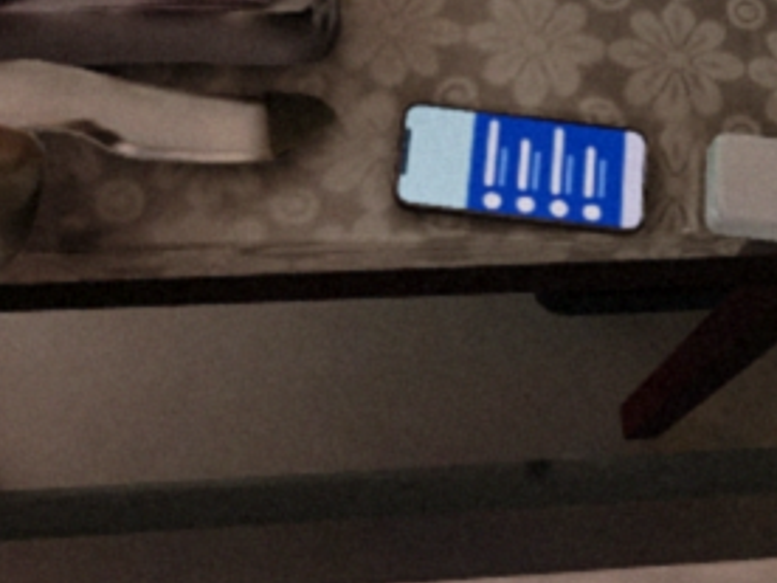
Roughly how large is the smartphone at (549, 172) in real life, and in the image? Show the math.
True size ~ 16.7 cm
Edges: (397, 154), (647, 184)
Size in the image = sqrt((647 - 397)**2 + (184 - 154)**2) = 252 px
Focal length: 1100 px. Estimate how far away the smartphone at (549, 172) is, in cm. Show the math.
Distance from the camera = focal length * true size / size in the image = 1100 * 16.7 / 252 = 72.9 cm
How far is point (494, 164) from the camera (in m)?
0.728
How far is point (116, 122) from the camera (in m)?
0.675
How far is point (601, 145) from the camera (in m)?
0.741
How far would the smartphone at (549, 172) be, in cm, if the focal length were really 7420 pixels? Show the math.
Distance from the camera = focal length * true size / size in the image = 7420 * 16.7 / 252 = 491.7 cm
